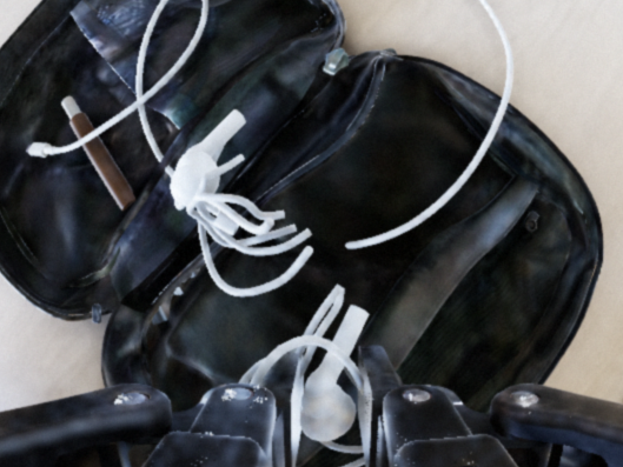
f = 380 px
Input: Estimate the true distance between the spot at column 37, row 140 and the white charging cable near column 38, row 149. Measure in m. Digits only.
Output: 0.019
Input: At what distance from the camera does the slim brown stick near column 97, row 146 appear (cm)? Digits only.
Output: 16.5
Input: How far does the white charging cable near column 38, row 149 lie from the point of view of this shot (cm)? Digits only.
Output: 16.5
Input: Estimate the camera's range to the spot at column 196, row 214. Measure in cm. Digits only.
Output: 10.2
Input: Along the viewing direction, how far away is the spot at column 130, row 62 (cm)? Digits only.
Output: 15.8
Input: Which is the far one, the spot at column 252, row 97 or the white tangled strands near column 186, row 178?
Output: spot at column 252, row 97
